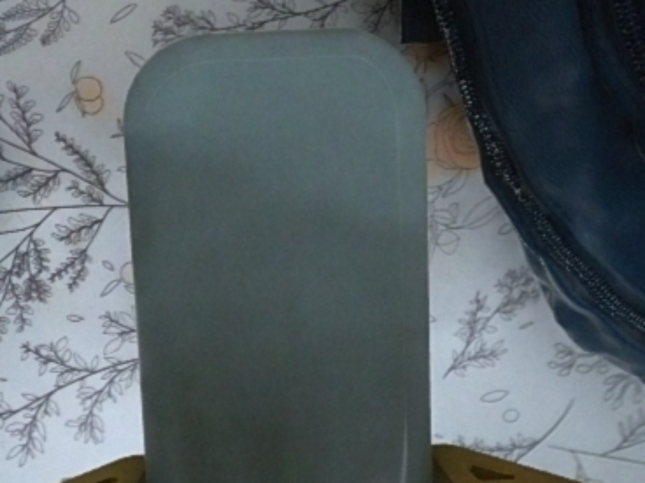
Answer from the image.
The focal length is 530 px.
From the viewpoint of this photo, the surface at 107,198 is 19 cm away.
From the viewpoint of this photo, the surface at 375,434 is 7 cm away.
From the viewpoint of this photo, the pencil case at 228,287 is 7 cm away.
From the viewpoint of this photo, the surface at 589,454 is 23 cm away.
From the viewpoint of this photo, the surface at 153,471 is 7 cm away.
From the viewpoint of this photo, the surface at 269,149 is 7 cm away.
